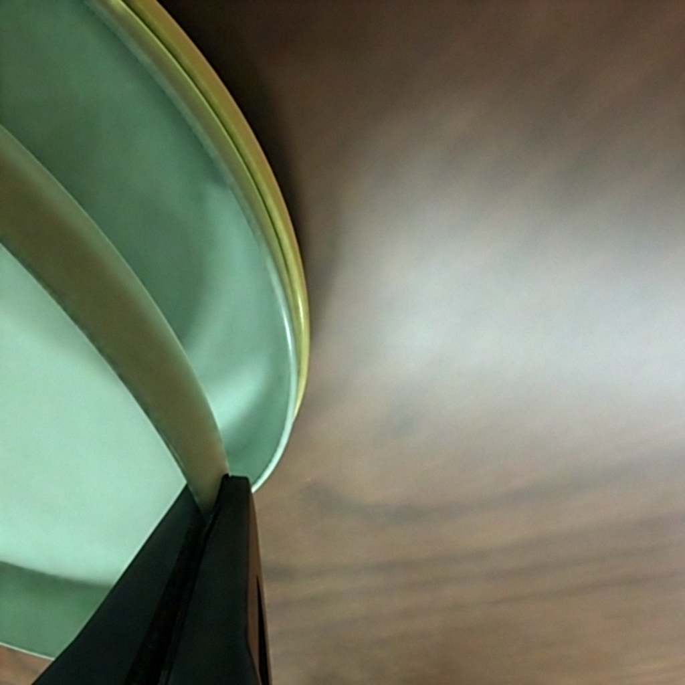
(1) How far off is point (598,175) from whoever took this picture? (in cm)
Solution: 12.0 cm
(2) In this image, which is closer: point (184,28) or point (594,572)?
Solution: point (184,28)
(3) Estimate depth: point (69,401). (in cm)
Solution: 11.6 cm
